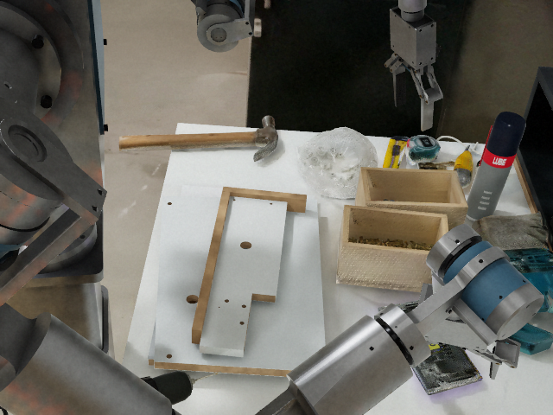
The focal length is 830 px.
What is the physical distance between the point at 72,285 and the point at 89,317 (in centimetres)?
6.2

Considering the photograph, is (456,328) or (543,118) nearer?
(456,328)

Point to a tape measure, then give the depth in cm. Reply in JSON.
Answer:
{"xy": [418, 150], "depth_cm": 156.3}

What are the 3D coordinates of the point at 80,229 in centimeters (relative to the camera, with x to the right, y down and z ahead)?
(-12.5, 1.4, 52.9)

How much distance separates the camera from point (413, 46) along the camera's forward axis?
138.8 cm

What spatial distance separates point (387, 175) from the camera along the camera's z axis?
1424 millimetres

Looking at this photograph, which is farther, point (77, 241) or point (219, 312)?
point (219, 312)

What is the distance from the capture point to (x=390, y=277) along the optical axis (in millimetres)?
1294

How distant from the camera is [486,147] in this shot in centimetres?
138.2

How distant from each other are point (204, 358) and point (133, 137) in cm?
56.9

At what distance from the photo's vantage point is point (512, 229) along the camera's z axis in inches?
54.72

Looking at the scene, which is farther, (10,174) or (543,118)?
(543,118)

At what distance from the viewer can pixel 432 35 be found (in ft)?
4.54

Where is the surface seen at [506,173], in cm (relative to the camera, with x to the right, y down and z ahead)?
(38.8, -5.8, 139.2)

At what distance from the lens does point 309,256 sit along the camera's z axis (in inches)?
51.73

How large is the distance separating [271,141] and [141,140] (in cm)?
24.6

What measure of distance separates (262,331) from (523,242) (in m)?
0.48

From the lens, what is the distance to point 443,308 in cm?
77.7

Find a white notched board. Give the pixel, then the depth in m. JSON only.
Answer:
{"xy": [231, 271], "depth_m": 1.248}
